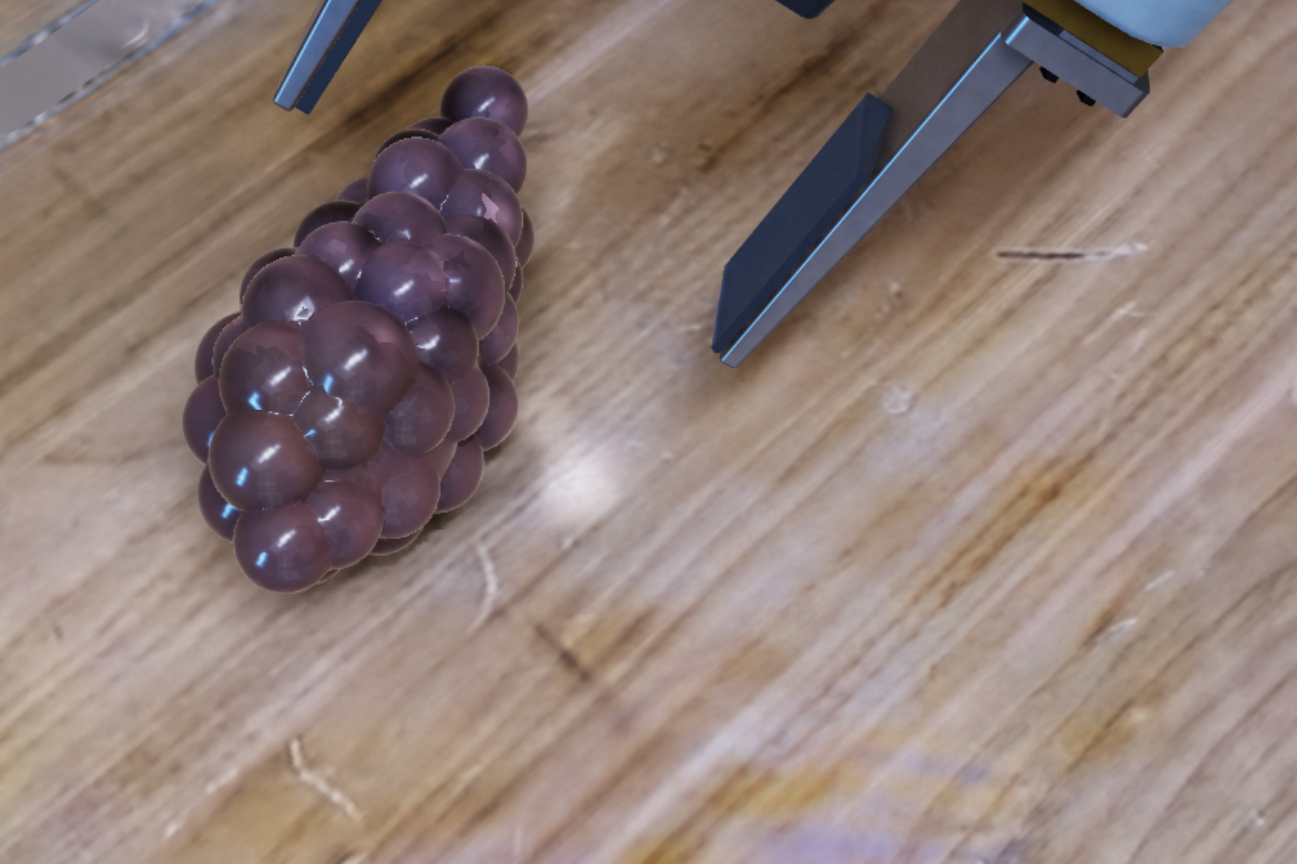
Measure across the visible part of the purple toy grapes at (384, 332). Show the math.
Physical size ≈ 6.1 cm
Opposite edges: (294, 235), (492, 448)
Size in the image = √((492 - 294)² + (448 - 235)²) = 291 px
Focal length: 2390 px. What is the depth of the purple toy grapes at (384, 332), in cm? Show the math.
Distance from the camera = focal length × physical size / size in the image = 2390 × 6.1 / 291 = 50.1 cm
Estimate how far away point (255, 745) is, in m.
0.496
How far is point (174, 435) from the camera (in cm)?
52.7
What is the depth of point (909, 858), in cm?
50.1
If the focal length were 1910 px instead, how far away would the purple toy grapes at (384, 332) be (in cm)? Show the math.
Distance from the camera = focal length × physical size / size in the image = 1910 × 6.1 / 291 = 40.0 cm
